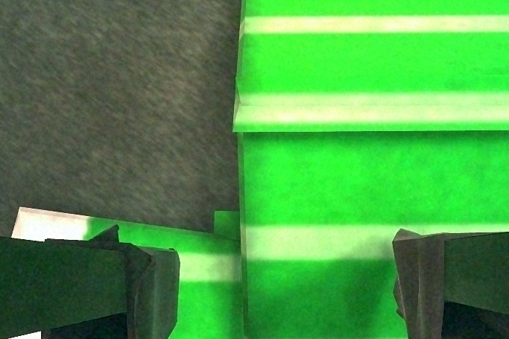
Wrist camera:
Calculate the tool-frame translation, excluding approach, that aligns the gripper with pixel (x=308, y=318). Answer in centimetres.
right 0.5 centimetres / down 1.4 centimetres
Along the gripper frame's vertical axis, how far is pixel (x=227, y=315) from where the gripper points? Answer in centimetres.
down 2.1 centimetres
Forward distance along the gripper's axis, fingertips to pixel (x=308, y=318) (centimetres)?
0.7 centimetres
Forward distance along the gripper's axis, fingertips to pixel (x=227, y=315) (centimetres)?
2.4 centimetres
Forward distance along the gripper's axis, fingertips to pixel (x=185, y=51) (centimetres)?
5.8 centimetres
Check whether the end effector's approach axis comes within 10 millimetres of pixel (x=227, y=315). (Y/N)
N
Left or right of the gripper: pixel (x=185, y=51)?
left
